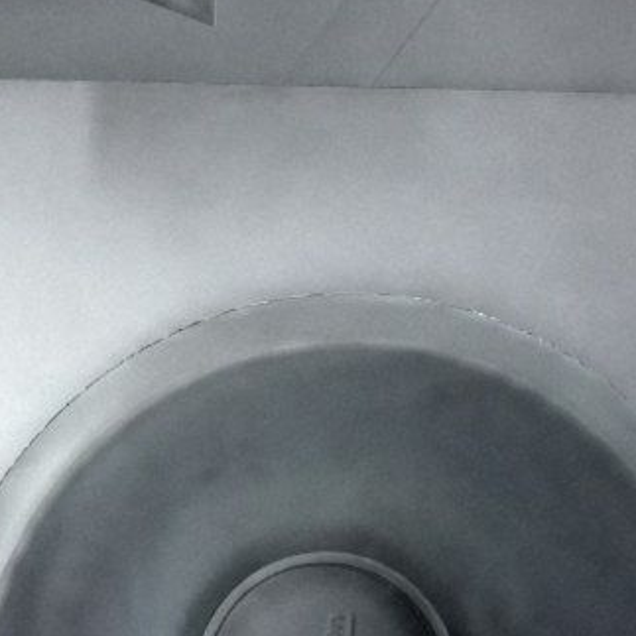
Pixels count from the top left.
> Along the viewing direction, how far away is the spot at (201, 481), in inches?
9.6 in
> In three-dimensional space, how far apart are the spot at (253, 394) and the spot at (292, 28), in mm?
79 mm
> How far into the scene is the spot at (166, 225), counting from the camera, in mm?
212 mm
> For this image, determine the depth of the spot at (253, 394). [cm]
22.8 cm
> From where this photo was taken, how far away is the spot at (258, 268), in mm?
212 mm
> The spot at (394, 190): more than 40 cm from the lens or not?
No
